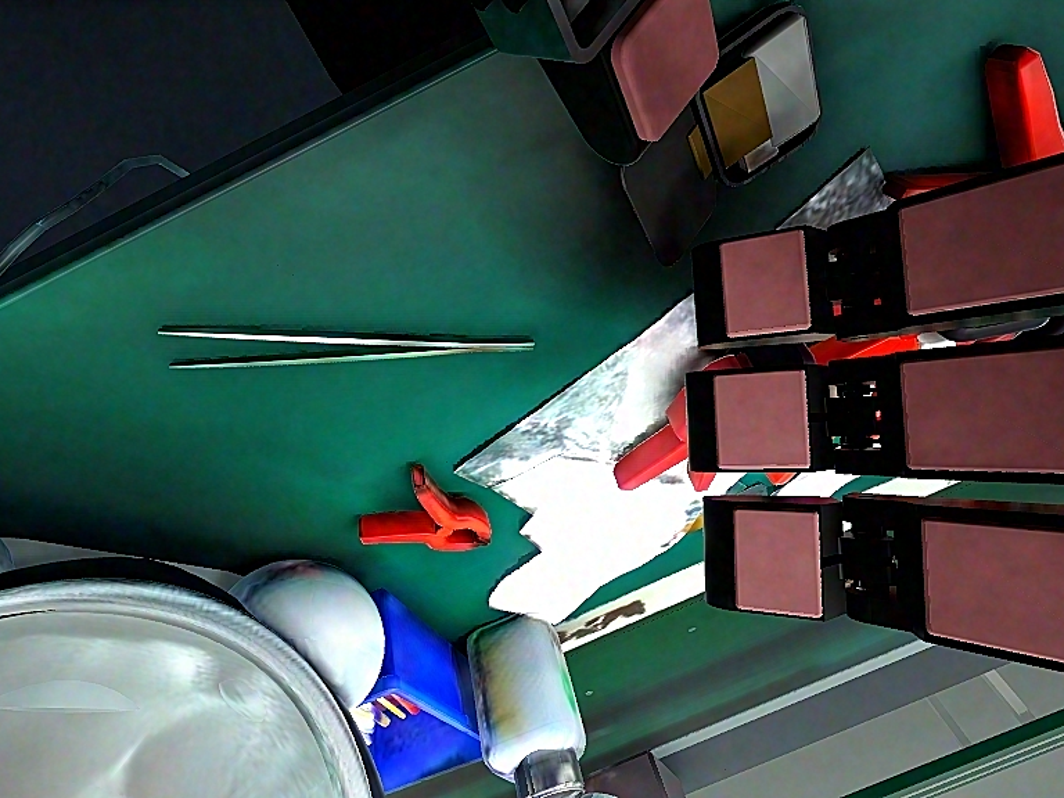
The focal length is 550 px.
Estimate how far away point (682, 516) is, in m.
0.30
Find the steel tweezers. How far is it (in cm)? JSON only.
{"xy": [412, 348], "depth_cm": 18.6}
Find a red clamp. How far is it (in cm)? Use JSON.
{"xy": [647, 460], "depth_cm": 23.9}
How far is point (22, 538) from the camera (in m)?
0.20
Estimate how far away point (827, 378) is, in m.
0.14
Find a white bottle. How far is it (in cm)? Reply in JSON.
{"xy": [541, 715], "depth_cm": 28.7}
